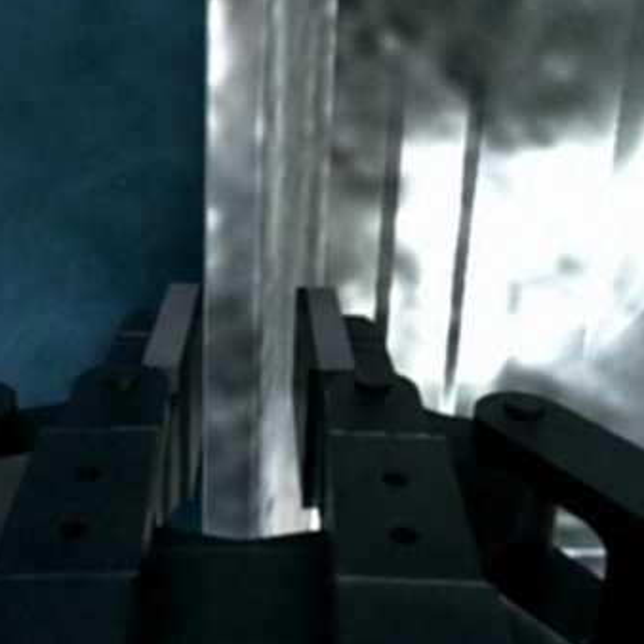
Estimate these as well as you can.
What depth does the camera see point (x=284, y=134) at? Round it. The camera is 14 cm from point (x=284, y=134).
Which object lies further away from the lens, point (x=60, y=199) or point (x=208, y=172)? It would be point (x=60, y=199).
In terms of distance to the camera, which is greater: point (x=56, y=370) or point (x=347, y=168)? Point (x=56, y=370) sits farther back.
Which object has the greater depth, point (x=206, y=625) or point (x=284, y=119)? My answer is point (x=284, y=119).
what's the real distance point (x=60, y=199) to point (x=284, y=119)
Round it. Just about 5 cm.
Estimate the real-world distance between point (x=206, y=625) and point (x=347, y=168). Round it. About 10 cm, straight-line.
